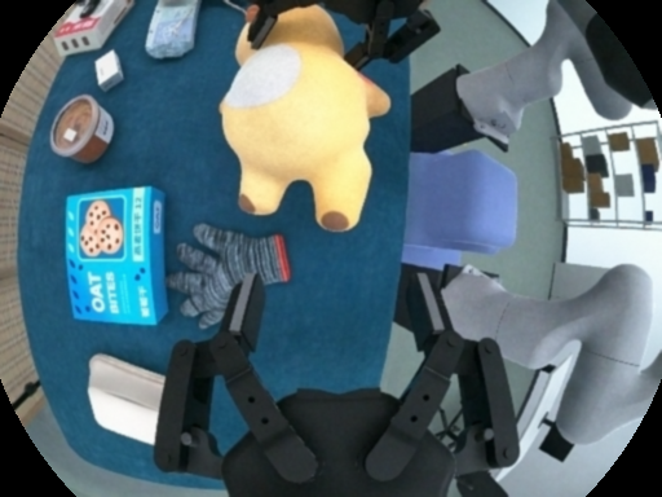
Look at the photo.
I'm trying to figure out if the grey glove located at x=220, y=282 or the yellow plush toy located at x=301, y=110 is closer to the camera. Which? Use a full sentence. Looking at the grey glove located at x=220, y=282 and the yellow plush toy located at x=301, y=110, the camera sits closer to the yellow plush toy.
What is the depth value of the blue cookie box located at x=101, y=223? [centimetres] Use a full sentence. In camera coordinates, the blue cookie box located at x=101, y=223 has a depth of 20.0 cm.
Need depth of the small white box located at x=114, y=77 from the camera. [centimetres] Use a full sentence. The camera sees the small white box located at x=114, y=77 at a depth of 20.0 cm.
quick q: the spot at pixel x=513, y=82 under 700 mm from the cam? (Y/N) Y.
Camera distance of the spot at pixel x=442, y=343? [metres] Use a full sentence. The spot at pixel x=442, y=343 lies at roughly 0.091 m from the camera.
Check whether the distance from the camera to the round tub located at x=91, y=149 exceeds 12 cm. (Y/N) Y.
